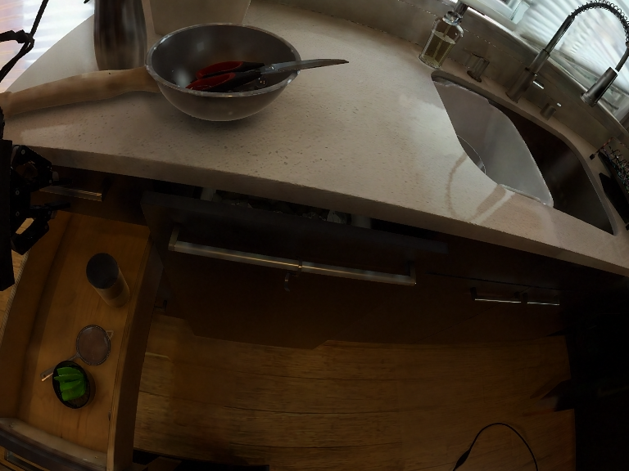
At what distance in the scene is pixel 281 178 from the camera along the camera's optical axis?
13.72 inches

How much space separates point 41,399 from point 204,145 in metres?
0.554

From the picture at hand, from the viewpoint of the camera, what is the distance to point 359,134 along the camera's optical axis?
1.404 ft

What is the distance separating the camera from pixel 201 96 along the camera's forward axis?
11.41 inches

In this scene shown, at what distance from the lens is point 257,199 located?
26.00 inches

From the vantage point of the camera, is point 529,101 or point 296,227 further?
point 529,101

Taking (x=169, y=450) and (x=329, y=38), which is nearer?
(x=329, y=38)

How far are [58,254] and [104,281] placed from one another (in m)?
0.143

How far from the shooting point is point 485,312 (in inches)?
31.91

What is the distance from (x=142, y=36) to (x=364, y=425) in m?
1.324

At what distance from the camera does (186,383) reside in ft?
3.161

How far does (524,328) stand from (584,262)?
0.702m

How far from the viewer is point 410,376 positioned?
118.9cm

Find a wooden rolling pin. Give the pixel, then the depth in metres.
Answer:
[97, 80], 0.313 metres

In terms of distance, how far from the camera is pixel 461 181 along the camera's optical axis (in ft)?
1.447

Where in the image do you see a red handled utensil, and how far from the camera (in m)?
(230, 80), 0.336 m

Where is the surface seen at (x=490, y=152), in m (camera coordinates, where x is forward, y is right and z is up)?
(0.798, 0.520, 0.246)

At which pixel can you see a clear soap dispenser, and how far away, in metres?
(432,51), 0.627 metres

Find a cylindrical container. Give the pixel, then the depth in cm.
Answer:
[115,295], 46.0 cm

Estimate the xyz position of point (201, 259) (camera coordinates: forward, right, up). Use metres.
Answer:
(0.453, -0.173, -0.037)

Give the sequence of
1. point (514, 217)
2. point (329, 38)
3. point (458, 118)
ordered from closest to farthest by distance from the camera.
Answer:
point (514, 217) < point (329, 38) < point (458, 118)
